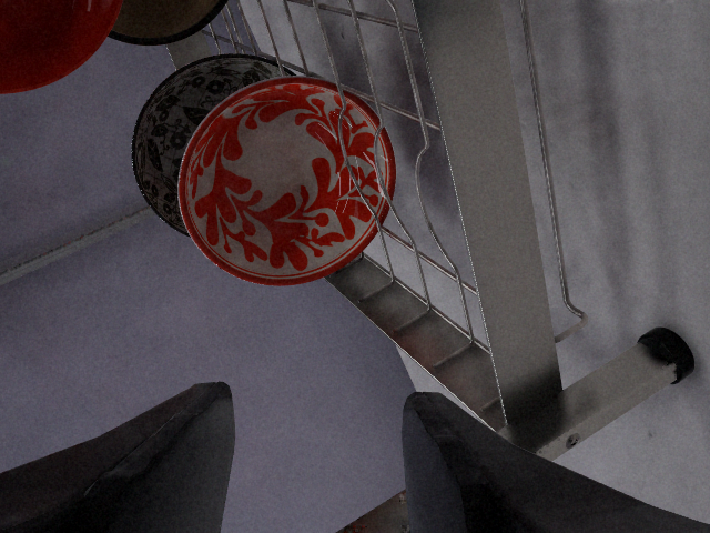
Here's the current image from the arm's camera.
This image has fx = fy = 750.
Which is further into the scene, the silver dish rack at [470, 67] or pixel [127, 131]? Answer in a sentence.
Answer:
Checking the silver dish rack at [470, 67] against pixel [127, 131], the farther from the camera turns out to be pixel [127, 131].
Give the depth of pixel [254, 251] relative to the camera. Tell me briefly.
Answer:
The camera is separated from pixel [254, 251] by 419 millimeters.
For this image, determine the depth of the red white patterned bowl at [272, 163]. Answer in a sentence.
Answer:
The red white patterned bowl at [272, 163] has a depth from the camera of 425 millimeters.
Find the depth of pixel [571, 245]. Tell me briefly.
Answer:
The picture puts pixel [571, 245] at a depth of 352 millimeters.
Which is more close to camera, pixel [227, 363] or pixel [245, 228]? Answer in a sentence.
Answer:
Of pixel [227, 363] and pixel [245, 228], nearest the camera position is pixel [245, 228].
Report the depth value at pixel [454, 210]. Tell me briefly.
Answer:
In camera coordinates, pixel [454, 210] has a depth of 443 millimeters.
Range to pixel [601, 514]? Answer in a sentence.
Answer:
From where the picture was taken, pixel [601, 514] is about 62 millimeters away.
